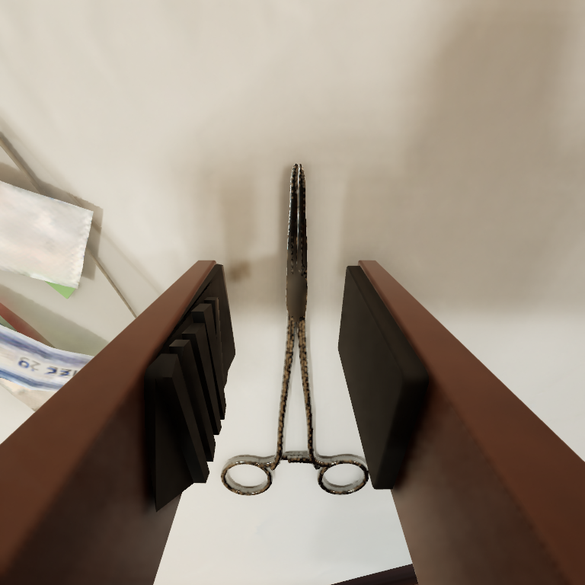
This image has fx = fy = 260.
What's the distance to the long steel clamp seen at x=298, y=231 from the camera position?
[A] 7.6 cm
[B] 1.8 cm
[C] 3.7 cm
[A] 7.6 cm
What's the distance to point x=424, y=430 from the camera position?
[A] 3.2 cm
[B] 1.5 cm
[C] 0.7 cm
[A] 3.2 cm
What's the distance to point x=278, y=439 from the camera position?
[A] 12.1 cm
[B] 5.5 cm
[A] 12.1 cm
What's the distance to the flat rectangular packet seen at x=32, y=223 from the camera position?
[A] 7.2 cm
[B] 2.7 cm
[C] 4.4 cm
[A] 7.2 cm
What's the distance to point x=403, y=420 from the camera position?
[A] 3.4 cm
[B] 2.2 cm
[A] 3.4 cm
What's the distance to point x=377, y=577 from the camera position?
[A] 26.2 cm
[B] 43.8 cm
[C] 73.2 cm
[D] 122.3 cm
[D] 122.3 cm
